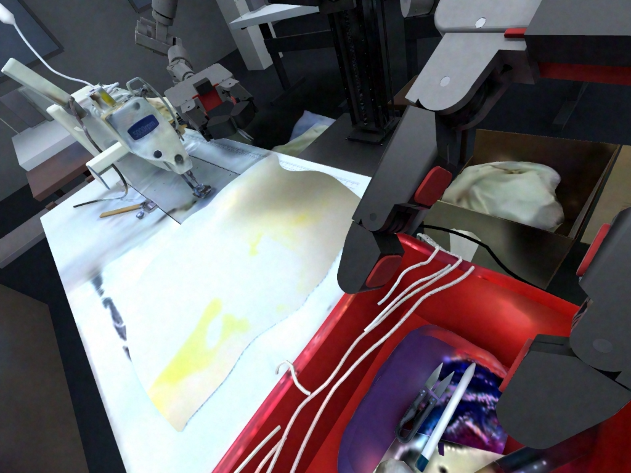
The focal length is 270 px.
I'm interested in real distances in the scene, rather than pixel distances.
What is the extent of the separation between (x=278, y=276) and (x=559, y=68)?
0.353 meters

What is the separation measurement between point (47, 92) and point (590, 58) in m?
0.741

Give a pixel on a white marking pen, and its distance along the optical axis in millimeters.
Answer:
[458, 392], 332 millimeters

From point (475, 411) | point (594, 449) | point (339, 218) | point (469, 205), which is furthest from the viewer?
point (469, 205)

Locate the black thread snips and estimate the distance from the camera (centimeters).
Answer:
[431,406], 33.1 centimeters

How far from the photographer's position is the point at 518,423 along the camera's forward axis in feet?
0.457

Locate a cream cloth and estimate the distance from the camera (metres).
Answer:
(202, 303), 0.418 metres

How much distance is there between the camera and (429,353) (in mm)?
378

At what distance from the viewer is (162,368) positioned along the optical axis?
1.227ft

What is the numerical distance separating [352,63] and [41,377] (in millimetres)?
1969

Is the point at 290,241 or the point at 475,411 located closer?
the point at 475,411

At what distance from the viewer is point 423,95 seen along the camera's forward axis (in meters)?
0.178

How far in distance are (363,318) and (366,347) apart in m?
0.055

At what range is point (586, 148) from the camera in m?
0.897

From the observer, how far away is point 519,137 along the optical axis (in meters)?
1.007

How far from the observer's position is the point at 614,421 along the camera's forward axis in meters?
0.255

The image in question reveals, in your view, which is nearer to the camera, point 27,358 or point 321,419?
point 321,419

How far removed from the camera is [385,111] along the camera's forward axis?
3.862ft

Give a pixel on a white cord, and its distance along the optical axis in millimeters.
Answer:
(335, 386), 318 millimeters

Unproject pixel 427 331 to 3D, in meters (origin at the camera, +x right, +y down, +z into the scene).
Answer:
(0.165, 0.140, 0.401)

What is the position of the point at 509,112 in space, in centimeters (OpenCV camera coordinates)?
(116.8, -74.6, 164.2)
